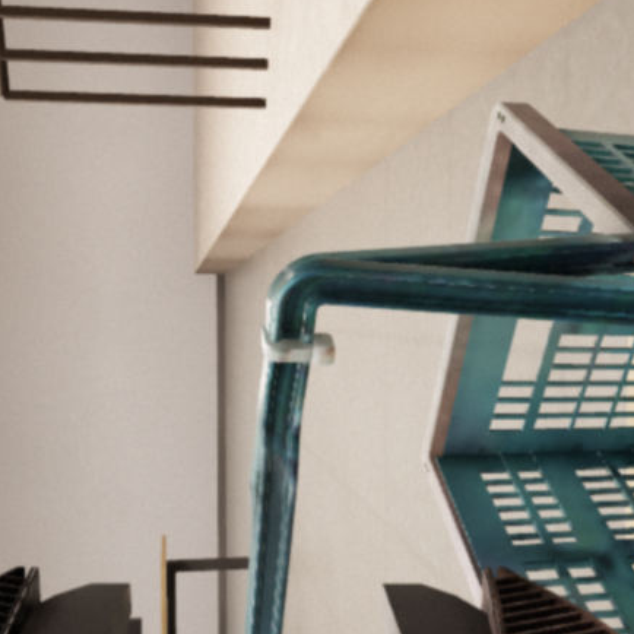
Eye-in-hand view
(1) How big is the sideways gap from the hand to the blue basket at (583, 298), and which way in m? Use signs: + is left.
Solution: -0.086
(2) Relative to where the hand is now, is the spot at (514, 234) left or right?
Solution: right
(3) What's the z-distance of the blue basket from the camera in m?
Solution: 0.224
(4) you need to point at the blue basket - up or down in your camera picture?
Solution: up
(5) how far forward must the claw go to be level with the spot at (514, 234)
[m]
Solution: 0.207
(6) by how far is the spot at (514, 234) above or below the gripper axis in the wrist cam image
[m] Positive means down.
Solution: -0.067
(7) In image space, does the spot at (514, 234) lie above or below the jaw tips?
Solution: above
